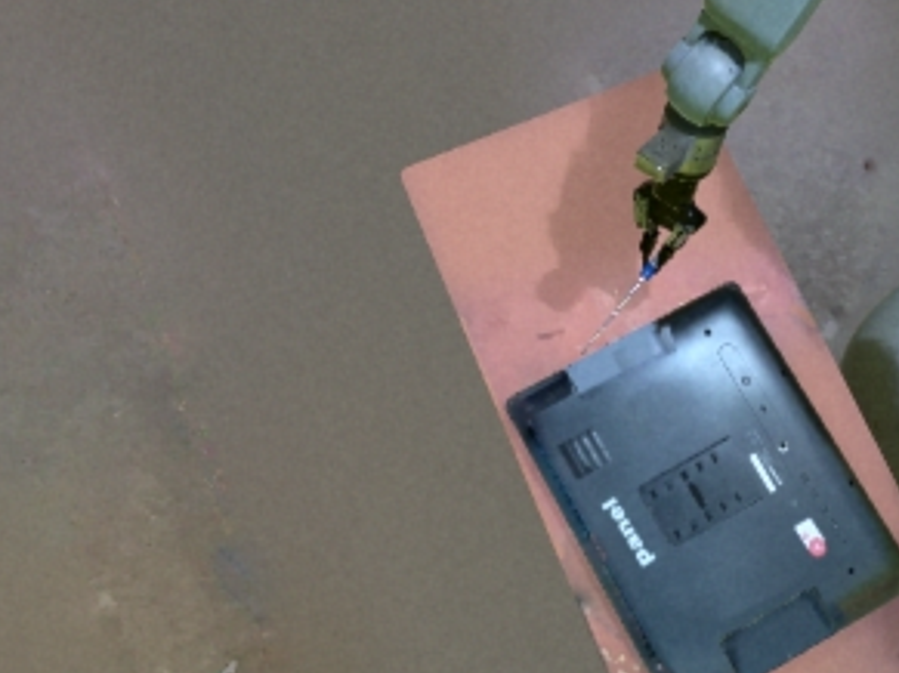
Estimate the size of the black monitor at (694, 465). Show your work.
Physical span: about 45.8 cm
Edge pixels: (623, 337), (799, 654)
Span in the image = sqrt((799 - 623)^2 + (654 - 337)^2) = 363 px
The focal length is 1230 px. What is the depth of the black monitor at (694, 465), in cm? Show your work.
Distance = focal length * physical span / span in the image = 1230 * 45.8 / 363 = 155.2 cm
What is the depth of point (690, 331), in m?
1.588
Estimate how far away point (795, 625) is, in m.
1.514
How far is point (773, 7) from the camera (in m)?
1.232
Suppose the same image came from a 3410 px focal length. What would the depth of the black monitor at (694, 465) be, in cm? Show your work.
Distance = focal length * physical span / span in the image = 3410 * 45.8 / 363 = 430.2 cm
